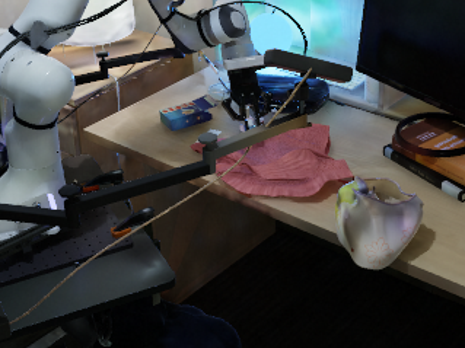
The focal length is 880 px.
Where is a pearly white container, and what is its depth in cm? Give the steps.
Position in the image: (394, 223)
Edges: (336, 197), (408, 243)
Apparent size = √((408 − 336)² + (243 − 197)²) = 85 px
Actual size ≈ 17.6 cm
Depth = focal length × actual size / apparent size = 880 × 17.6 / 85 = 182.2 cm
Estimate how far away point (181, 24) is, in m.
2.216
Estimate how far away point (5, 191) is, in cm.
186.7
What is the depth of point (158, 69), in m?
2.983
